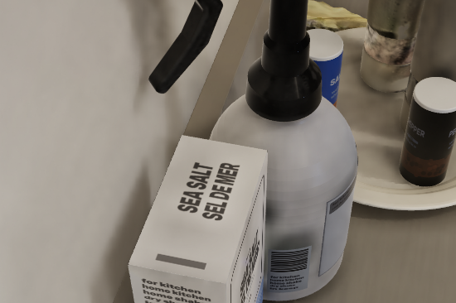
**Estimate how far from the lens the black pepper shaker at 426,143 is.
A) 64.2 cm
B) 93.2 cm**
A

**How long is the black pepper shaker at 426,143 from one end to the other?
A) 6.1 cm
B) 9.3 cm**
B

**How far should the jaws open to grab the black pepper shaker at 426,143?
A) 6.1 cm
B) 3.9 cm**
B

